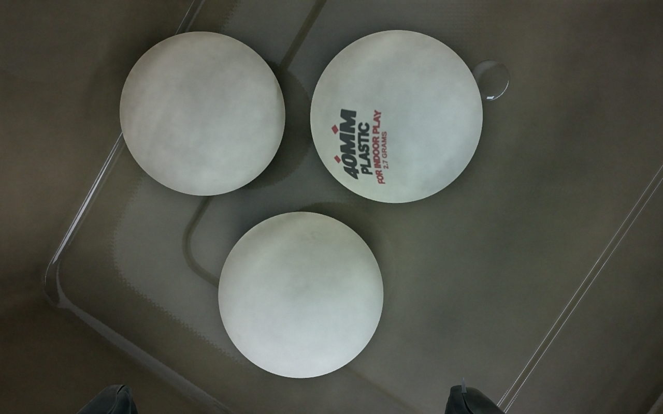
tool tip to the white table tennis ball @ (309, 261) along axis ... 3.8 centimetres.
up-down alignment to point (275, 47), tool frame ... Up 5.8 centimetres.
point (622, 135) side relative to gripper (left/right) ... Right.
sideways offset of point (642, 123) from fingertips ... Right 8.7 centimetres.
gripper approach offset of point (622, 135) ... 6.6 centimetres.
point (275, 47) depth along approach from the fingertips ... 9.1 centimetres.
